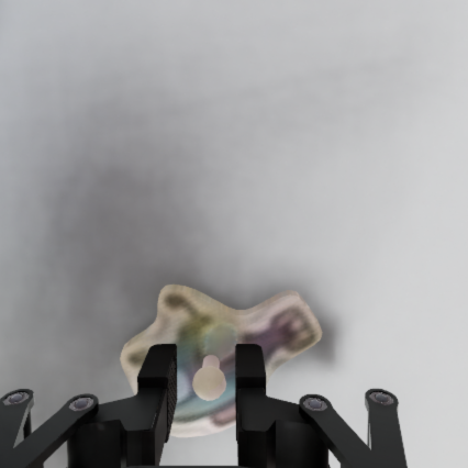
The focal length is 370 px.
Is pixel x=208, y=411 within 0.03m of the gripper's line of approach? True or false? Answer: true
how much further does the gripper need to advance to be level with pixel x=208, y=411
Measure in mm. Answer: 8
